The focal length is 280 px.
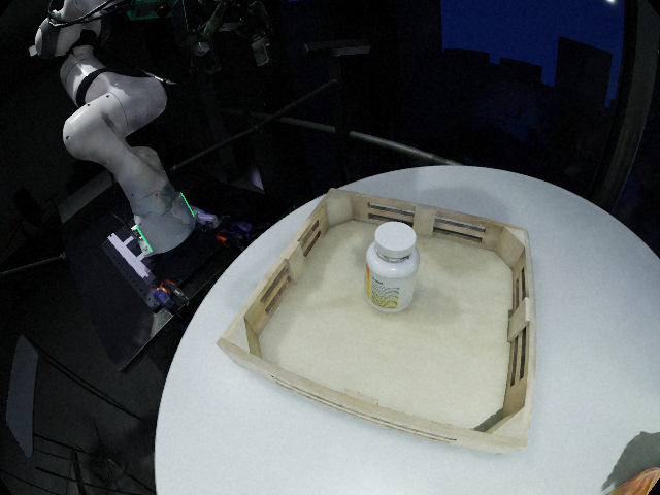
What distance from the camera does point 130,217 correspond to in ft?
2.692

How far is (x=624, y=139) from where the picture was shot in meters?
0.354

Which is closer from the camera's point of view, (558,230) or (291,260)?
(291,260)

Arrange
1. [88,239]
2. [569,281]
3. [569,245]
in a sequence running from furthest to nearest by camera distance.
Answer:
[88,239] → [569,245] → [569,281]

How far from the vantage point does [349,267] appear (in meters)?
0.371

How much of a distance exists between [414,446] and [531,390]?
120 mm

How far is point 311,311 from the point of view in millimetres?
327

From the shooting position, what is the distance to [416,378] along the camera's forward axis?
253 mm

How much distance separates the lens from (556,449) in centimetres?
16.2

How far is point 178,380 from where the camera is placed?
273 millimetres

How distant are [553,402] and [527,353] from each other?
8.8cm

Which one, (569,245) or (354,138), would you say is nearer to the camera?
(569,245)

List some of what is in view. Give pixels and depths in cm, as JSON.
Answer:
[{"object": "wooden crate", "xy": [467, 351], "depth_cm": 26.4}, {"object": "white bottle", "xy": [396, 283], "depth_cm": 26.9}, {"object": "bottle cap", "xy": [388, 242], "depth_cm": 25.5}]

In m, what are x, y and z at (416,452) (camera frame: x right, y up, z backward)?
(0.080, -0.191, -0.201)

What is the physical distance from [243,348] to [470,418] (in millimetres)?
234

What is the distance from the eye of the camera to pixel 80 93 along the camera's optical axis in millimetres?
356

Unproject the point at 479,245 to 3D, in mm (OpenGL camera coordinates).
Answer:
(218, 2, -366)

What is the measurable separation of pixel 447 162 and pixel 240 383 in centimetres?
91.7
